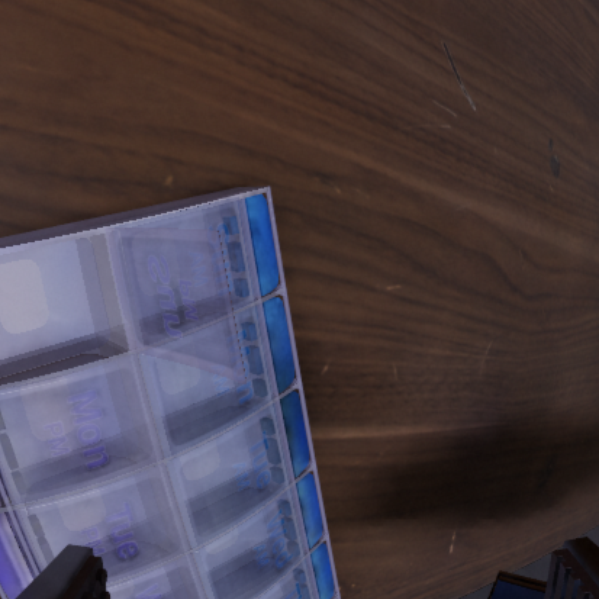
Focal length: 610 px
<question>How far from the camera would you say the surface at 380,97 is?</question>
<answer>9.1 in</answer>
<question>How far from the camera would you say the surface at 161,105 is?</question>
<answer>6.7 in</answer>
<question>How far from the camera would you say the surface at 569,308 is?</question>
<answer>14.2 in</answer>
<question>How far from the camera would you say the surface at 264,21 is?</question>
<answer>7.5 in</answer>
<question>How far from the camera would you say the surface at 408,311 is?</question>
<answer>10.0 in</answer>
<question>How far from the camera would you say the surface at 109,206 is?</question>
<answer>6.5 in</answer>
